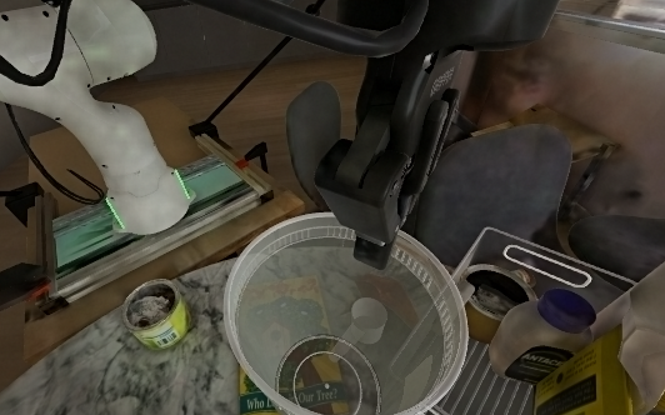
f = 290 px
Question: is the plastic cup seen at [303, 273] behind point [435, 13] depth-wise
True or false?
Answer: true

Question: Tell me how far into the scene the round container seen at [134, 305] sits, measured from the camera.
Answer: The camera is 37.7 cm from the round container seen at [134, 305].

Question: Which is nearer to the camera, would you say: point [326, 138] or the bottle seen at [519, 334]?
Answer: The bottle seen at [519, 334] sits closer.

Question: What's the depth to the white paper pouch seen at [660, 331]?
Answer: 22.1 cm from the camera.

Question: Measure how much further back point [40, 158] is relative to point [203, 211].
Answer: 25.2 cm behind.

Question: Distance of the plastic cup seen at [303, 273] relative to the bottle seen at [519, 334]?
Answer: It's about 25.8 cm.

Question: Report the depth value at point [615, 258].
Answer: I'd estimate 95.0 cm.

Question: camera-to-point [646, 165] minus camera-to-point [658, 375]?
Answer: by 116.6 cm

